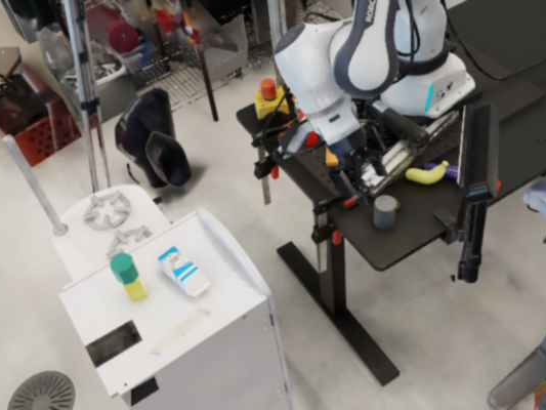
Prompt: the camera and the toy cabinet near (220, 233) more than 8 feet apart?
[a] Yes
[b] No
Response: [b] No

Prompt: Is the green octagonal block near (122, 271) less than 2 feet from the camera?
[a] Yes
[b] No
Response: [b] No

Prompt: Of the two, the black cylinder near (403, 125) and the blue white box near (179, 274), which is closest to the camera?
[a] the blue white box
[b] the black cylinder
Response: [a] the blue white box

Prompt: Estimate the distance that separates point (76, 230) and the black cylinder near (403, 125).
[a] 11 feet
[b] 3 feet
[c] 6 feet
Response: [b] 3 feet

Prompt: Distance of the grey cylinder near (389, 205) from the lens?
[a] 1 foot
[b] 4 feet
[c] 2 feet
[d] 7 feet
Response: [b] 4 feet

Prompt: Could you check which is nearer to the camera, the yellow toy banana near (437, 175) or point (135, 324)?
[a] the yellow toy banana near (437, 175)
[b] point (135, 324)
Response: [b] point (135, 324)

Prompt: How far is point (76, 230) from me, looking through this camera?
[a] 8 feet
[b] 5 feet
Response: [b] 5 feet

